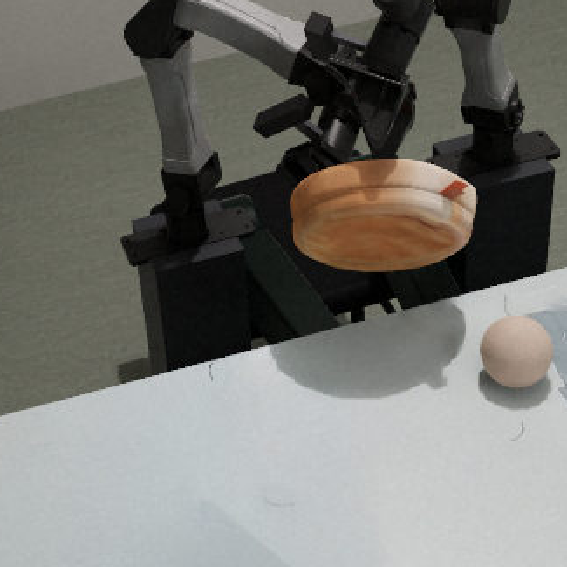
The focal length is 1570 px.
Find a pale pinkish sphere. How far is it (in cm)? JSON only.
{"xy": [512, 365], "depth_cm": 189.5}
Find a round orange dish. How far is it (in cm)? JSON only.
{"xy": [335, 218], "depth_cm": 190.6}
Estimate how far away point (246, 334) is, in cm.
248.2
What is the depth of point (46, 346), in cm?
331.5
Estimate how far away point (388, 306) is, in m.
2.957
